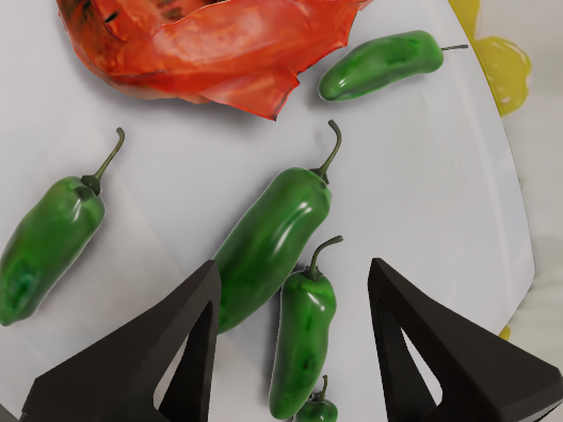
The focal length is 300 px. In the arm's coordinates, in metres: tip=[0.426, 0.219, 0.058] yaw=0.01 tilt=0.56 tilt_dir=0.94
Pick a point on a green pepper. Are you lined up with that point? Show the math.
Green pepper: at (287, 394)
Spot straight below the gripper: (254, 236)
Error right in the picture ≈ 0.017 m
Error up in the picture ≈ -0.124 m
Picture right, in the arm's axes = (cos(yaw), sin(yaw)) = (cos(0.01), sin(0.01)) = (1.000, 0.010)
Picture up, in the arm's axes = (-sin(yaw), cos(yaw)) = (-0.010, 1.000)
Move = error right × picture right + error up × picture up = 0.017 × (1.000, 0.010) + (-0.124) × (-0.010, 1.000) = (0.018, -0.124) m
Goal = tip + move = (0.426, 0.219) + (0.018, -0.124) = (0.444, 0.095) m
Distance to move = √(0.018² + (-0.124)²) = 0.125 m
Lined up (within 0.02 m)? 0.125 ≥ 0.02, so no
